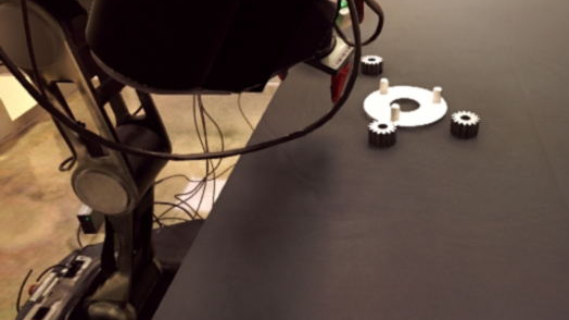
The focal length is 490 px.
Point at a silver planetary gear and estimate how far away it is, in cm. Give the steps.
Location: (470, 125)
Edge pixels: (450, 123), (478, 127)
Apparent span = √((478 − 450)² + (127 − 123)²) = 28 px
Physical span ≈ 4.2 cm
Depth = focal length × physical span ÷ apparent span = 490 × 4.2 ÷ 28 = 73.5 cm
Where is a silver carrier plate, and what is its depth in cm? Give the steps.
Location: (388, 96)
Edge pixels: (364, 99), (446, 112)
Apparent span = √((446 − 364)² + (112 − 99)²) = 83 px
Physical span ≈ 13.9 cm
Depth = focal length × physical span ÷ apparent span = 490 × 13.9 ÷ 83 = 82.1 cm
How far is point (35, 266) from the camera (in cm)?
175.3
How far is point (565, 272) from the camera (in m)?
0.52
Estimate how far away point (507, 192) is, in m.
0.63
